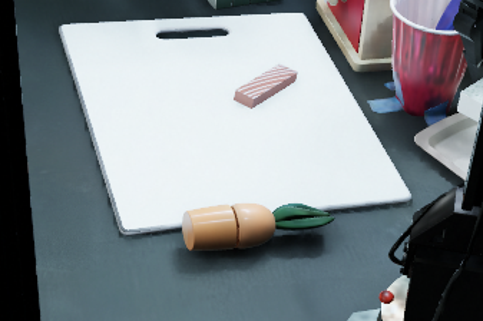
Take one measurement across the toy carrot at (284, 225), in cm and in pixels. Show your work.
True size ≈ 8.0 cm
Opposite edges: (236, 225), (323, 225)
Size in pixels = 323 - 236 = 87 px
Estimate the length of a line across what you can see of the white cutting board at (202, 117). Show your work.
True size ≈ 27.7 cm
Opposite edges: (90, 131), (355, 99)
Size in pixels = √((355 - 90)² + (131 - 99)²) = 267 px
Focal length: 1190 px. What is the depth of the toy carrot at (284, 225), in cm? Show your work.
Distance = focal length × true size / size in pixels = 1190 × 8.0 / 87 = 109.4 cm
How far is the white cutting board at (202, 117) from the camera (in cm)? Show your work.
Distance = focal length × true size / size in pixels = 1190 × 27.7 / 267 = 123.5 cm
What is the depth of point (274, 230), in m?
1.06
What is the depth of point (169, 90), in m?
1.22
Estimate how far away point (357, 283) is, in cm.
105.5
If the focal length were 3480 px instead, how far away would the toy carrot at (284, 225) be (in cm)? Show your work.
Distance = focal length × true size / size in pixels = 3480 × 8.0 / 87 = 320.0 cm
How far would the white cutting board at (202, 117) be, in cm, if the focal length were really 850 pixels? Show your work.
Distance = focal length × true size / size in pixels = 850 × 27.7 / 267 = 88.2 cm
